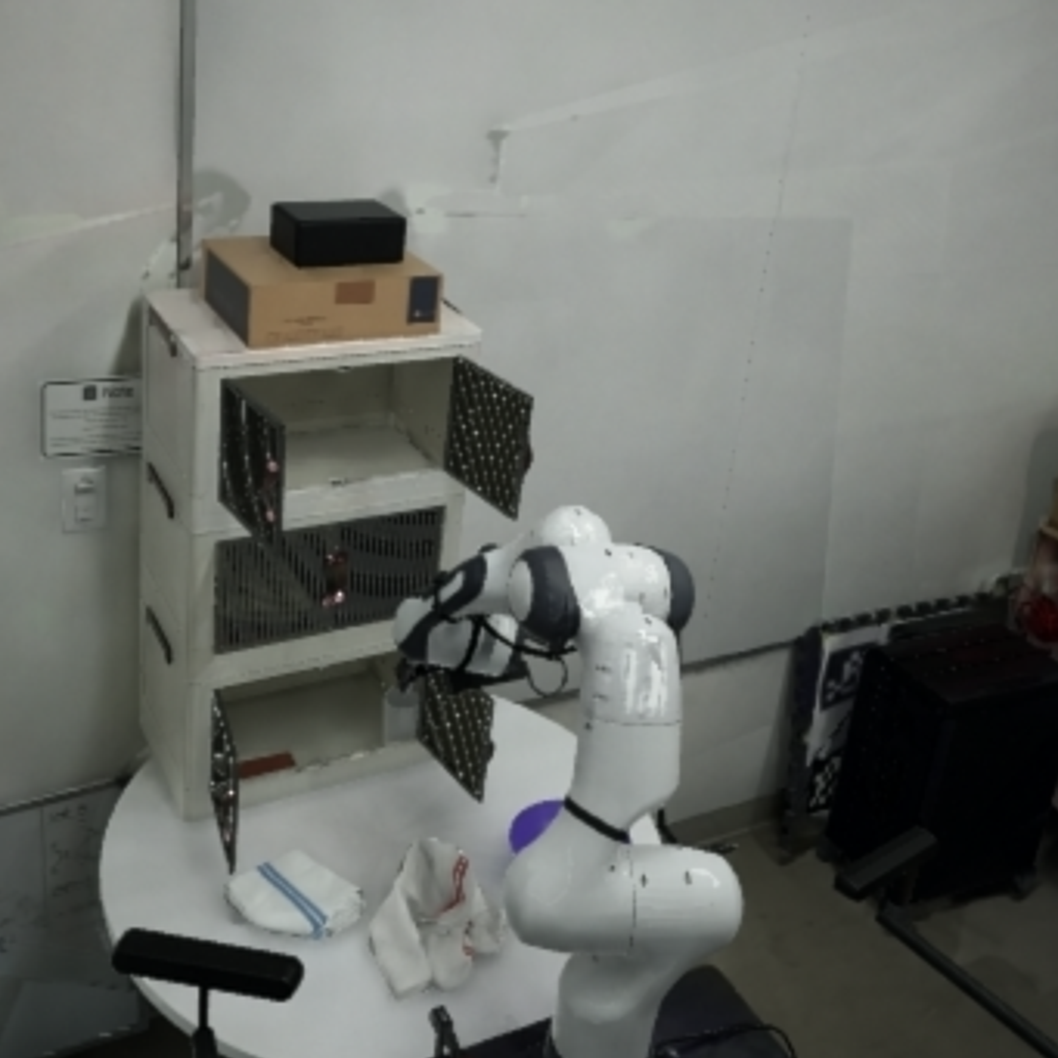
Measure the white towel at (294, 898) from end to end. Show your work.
Real size: about 16.7 cm
Edges: (251, 869), (342, 930)
Size in pixels = sqrt((342 - 251)^2 + (930 - 869)^2) = 110 px
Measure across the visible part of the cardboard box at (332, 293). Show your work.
Real size: about 39.0 cm
Edges: (199, 293), (442, 293)
Size in pixels = 442 - 199 = 243 px
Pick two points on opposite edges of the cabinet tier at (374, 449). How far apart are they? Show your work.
Real size: about 63.2 cm
Edges: (142, 423), (529, 467)
Size in pixels = sqrt((529 - 142)^2 + (467 - 423)^2) = 389 px
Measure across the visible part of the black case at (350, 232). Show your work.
Real size: about 20.8 cm
Edges: (270, 236), (405, 230)
Size in pixels = sqrt((405 - 270)^2 + (236 - 230)^2) = 135 px
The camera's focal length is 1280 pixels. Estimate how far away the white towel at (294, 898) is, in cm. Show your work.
Distance from the camera = focal length * real size / size in pixels = 1280 * 16.7 / 110 = 194.3 cm
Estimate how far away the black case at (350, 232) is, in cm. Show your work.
Distance from the camera = focal length * real size / size in pixels = 1280 * 20.8 / 135 = 197.2 cm
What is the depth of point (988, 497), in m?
3.263
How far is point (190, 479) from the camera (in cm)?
188.4
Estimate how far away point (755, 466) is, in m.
2.846
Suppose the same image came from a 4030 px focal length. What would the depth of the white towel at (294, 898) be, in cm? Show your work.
Distance from the camera = focal length * real size / size in pixels = 4030 * 16.7 / 110 = 611.8 cm
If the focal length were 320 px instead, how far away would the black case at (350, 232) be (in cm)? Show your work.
Distance from the camera = focal length * real size / size in pixels = 320 * 20.8 / 135 = 49.3 cm
